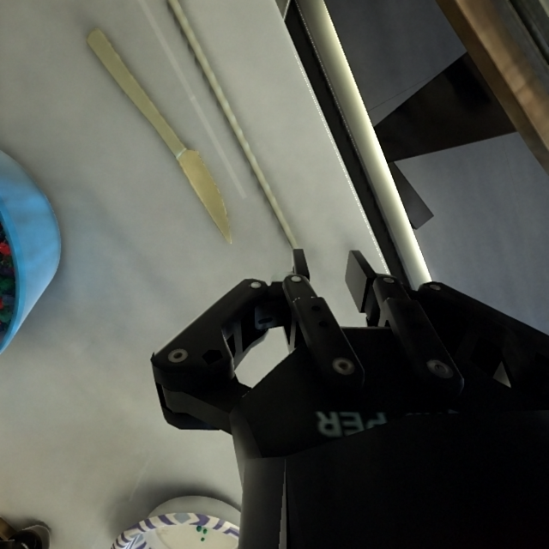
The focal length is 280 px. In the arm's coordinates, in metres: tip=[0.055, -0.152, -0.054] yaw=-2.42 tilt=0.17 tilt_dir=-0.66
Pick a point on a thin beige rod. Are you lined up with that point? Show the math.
Thin beige rod: at (220, 95)
Going straight down, the gripper lands at: (317, 252)
Error right in the image ≈ -0.066 m
Error up in the image ≈ 0.098 m
Image right, in the arm's axes = (cos(yaw), sin(yaw)) = (cos(-2.42), sin(-2.42)) = (-0.751, -0.661)
Image up, in the arm's axes = (-sin(yaw), cos(yaw)) = (0.661, -0.751)
Move = error right × image right + error up × image up = -0.066 × (-0.751, -0.661) + 0.098 × (0.661, -0.751) = (0.114, -0.030) m
Target = tip + move = (0.055, -0.152) + (0.114, -0.030) = (0.169, -0.182) m
Length of the move = √(0.114² + (-0.030)²) = 0.118 m
Lined up (within 0.02 m)? 0.118 ≥ 0.02, so no
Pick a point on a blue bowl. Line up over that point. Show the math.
Blue bowl: at (28, 205)
Going straight down, the gripper lands at: (317, 252)
Error right in the image ≈ -0.176 m
Error up in the image ≈ 0.031 m
Image right, in the arm's axes = (cos(yaw), sin(yaw)) = (cos(-2.42), sin(-2.42)) = (-0.751, -0.661)
Image up, in the arm's axes = (-sin(yaw), cos(yaw)) = (0.661, -0.751)
Move = error right × image right + error up × image up = -0.176 × (-0.751, -0.661) + 0.031 × (0.661, -0.751) = (0.153, 0.093) m
Target = tip + move = (0.055, -0.152) + (0.153, 0.093) = (0.208, -0.059) m
Length of the move = √(0.153² + 0.093²) = 0.179 m
Lined up already (within 0.02 m)? 0.179 ≥ 0.02, so no
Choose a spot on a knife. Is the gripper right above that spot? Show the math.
Knife: at (116, 68)
Going straight down, the gripper lands at: (317, 252)
Error right in the image ≈ -0.130 m
Error up in the image ≈ 0.112 m
Image right, in the arm's axes = (cos(yaw), sin(yaw)) = (cos(-2.42), sin(-2.42)) = (-0.751, -0.661)
Image up, in the arm's axes = (-sin(yaw), cos(yaw)) = (0.661, -0.751)
Move = error right × image right + error up × image up = -0.130 × (-0.751, -0.661) + 0.112 × (0.661, -0.751) = (0.172, 0.002) m
Target = tip + move = (0.055, -0.152) + (0.172, 0.002) = (0.227, -0.150) m
Length of the move = √(0.172² + 0.002²) = 0.172 m
Lined up (within 0.02 m)? 0.172 ≥ 0.02, so no
